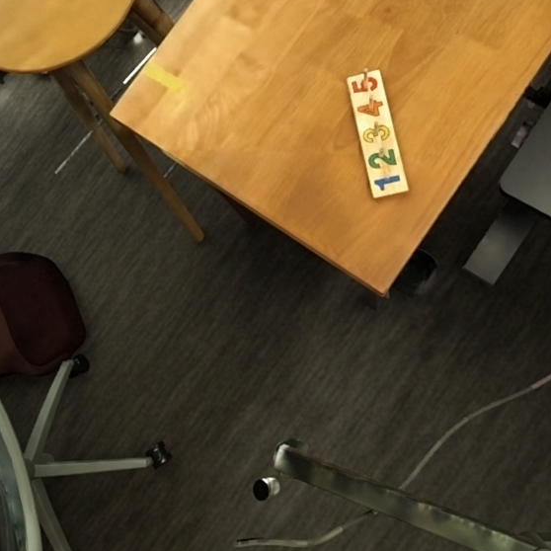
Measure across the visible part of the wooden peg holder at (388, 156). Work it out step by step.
Physical size ≈ 20.1 cm
Opposite edges: (363, 74), (391, 196)
Size in pixels = √((391 - 363)² + (196 - 74)²) = 125 px
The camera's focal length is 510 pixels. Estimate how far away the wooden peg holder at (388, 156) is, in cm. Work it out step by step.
Distance = focal length × physical size / size in pixels = 510 × 20.1 / 125 = 82.0 cm
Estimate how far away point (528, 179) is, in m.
0.769
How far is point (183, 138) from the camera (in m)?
0.907
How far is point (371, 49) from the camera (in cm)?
86.7
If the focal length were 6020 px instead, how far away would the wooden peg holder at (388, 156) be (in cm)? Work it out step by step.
Distance = focal length × physical size / size in pixels = 6020 × 20.1 / 125 = 968.0 cm
